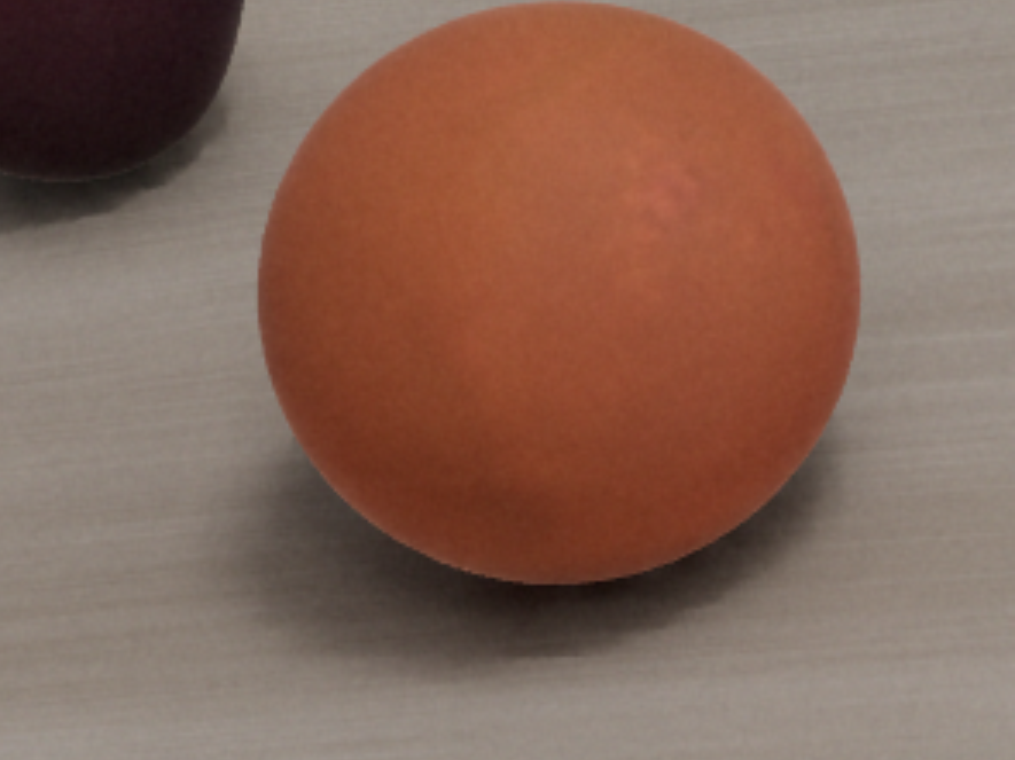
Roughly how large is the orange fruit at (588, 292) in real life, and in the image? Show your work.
Physical span ≈ 7.5 cm
Endpoints: (258, 292), (860, 292)
Span in pixels = 860 - 258 = 602 px
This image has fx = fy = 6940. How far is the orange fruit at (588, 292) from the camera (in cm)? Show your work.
Depth = focal length × physical span / span in pixels = 6940 × 7.5 / 602 = 86.5 cm
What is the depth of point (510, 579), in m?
0.867
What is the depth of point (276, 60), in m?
1.023
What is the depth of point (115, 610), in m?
0.901
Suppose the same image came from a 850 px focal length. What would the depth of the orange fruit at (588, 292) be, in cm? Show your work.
Depth = focal length × physical span / span in pixels = 850 × 7.5 / 602 = 10.6 cm
